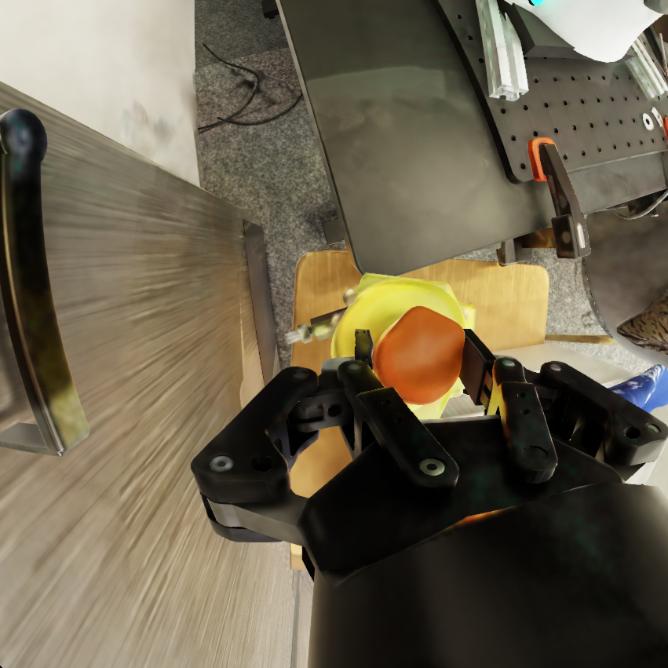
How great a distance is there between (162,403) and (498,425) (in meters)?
0.334

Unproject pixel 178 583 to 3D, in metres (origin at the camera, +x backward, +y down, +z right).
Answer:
(-0.272, 0.257, -0.156)

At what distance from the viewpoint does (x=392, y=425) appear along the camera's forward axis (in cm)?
8.6

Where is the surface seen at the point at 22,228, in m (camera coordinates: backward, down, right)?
(-0.089, -0.034, -0.116)

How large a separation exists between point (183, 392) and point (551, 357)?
41.9 centimetres

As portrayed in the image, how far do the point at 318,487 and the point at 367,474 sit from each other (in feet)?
1.270

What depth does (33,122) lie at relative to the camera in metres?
0.084

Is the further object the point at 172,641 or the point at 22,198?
the point at 172,641

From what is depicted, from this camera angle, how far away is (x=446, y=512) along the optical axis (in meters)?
0.066

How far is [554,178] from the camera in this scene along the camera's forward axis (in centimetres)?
22.4

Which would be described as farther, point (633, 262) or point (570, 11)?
point (633, 262)

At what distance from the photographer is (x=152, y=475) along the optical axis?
287 millimetres

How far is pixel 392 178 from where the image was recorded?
0.823ft

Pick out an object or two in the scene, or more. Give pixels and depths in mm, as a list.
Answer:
- clamp (566, 228): 225 mm

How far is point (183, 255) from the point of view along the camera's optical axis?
0.423 meters

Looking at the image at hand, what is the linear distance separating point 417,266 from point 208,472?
23.1cm

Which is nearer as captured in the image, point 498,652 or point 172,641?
point 498,652

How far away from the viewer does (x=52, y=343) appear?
10.6 centimetres
